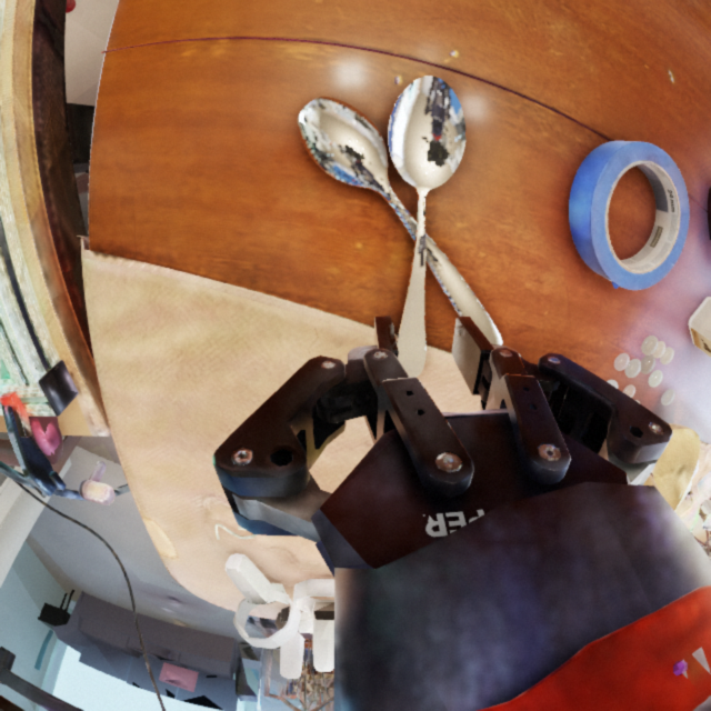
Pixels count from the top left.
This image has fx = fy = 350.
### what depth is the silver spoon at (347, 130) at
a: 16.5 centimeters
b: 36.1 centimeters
a

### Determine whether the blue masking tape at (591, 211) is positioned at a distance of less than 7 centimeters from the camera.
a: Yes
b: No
b

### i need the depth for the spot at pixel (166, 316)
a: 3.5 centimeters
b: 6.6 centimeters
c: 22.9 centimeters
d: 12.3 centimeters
c

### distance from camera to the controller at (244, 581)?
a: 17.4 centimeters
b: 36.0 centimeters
b

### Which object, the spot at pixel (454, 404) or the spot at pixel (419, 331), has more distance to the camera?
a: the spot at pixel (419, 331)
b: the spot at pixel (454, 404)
b

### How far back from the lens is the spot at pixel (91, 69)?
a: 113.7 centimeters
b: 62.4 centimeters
b

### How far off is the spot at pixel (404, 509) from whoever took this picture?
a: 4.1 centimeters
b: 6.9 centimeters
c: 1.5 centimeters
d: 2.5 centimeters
b

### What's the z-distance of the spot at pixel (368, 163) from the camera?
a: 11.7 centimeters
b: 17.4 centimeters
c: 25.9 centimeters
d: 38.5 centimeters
b

